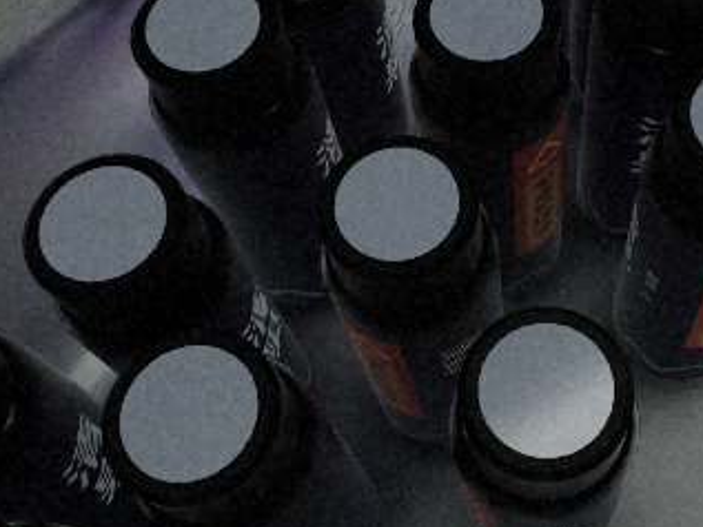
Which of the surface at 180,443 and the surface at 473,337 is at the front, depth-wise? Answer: The surface at 180,443
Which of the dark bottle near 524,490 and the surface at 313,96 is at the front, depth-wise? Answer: The dark bottle near 524,490
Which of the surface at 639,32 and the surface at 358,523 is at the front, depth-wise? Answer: The surface at 639,32
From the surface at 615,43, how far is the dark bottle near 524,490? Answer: Approx. 9.2 centimeters
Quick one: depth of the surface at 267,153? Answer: Approx. 21.9 centimeters
